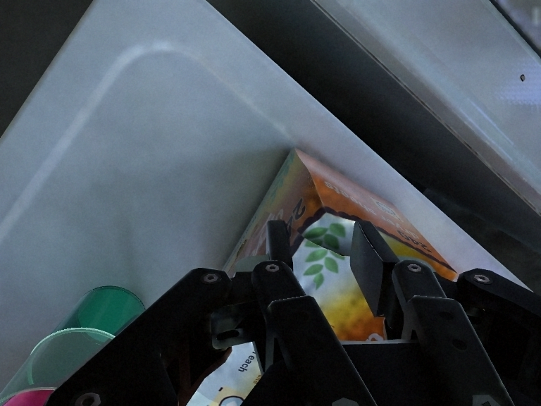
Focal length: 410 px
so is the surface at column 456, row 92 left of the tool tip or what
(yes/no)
no
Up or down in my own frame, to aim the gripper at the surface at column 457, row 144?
down
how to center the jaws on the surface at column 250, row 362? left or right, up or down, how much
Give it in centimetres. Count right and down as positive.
-2.9, 11.1
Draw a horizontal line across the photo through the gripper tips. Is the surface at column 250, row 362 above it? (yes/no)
no
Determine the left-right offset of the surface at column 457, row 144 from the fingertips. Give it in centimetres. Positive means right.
19.6
